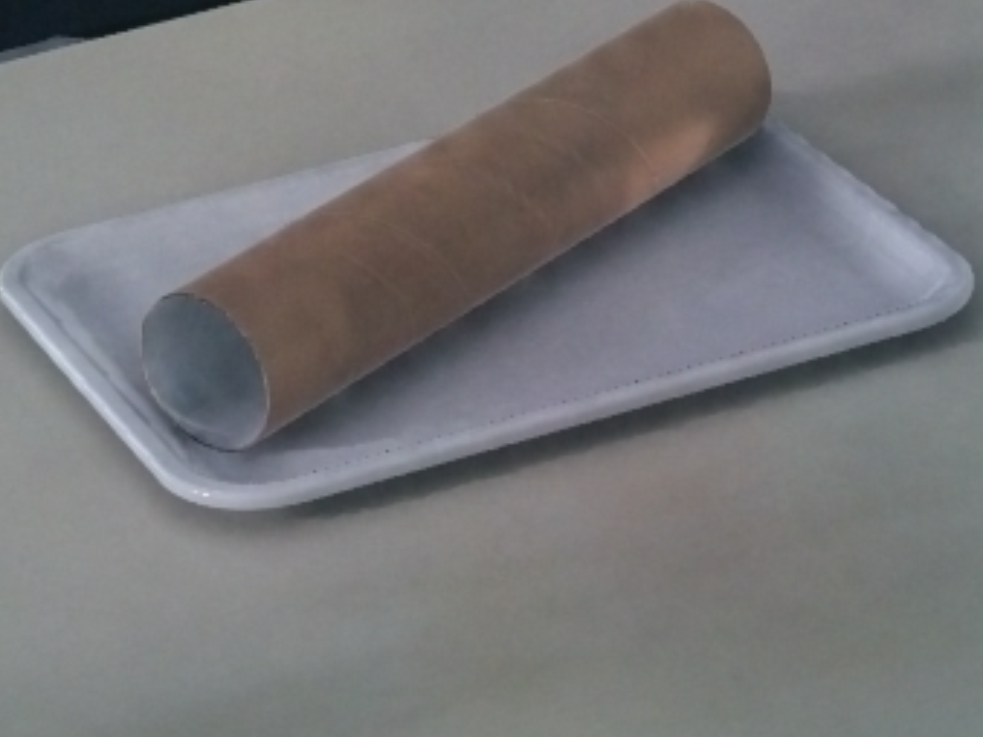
What would you say the width of the brown cardboard tube at column 297, row 338 is (centimeters)? Round it. Answer: about 5 cm
Guess how far the brown cardboard tube at column 297, row 338 is from the lens. Report lengths in centimeters. Round it. Answer: about 136 cm
